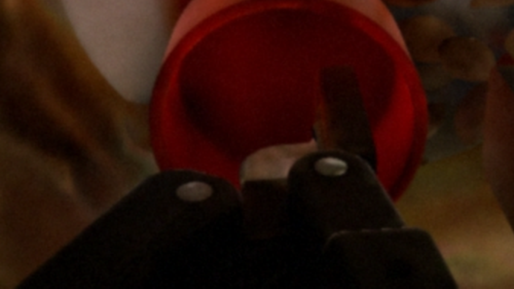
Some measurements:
[INFO] tool tip to the spot at x=443, y=69 along axis: 3.6cm
[INFO] the spot at x=443, y=69 horizontal offset from tool tip: right by 1.3cm
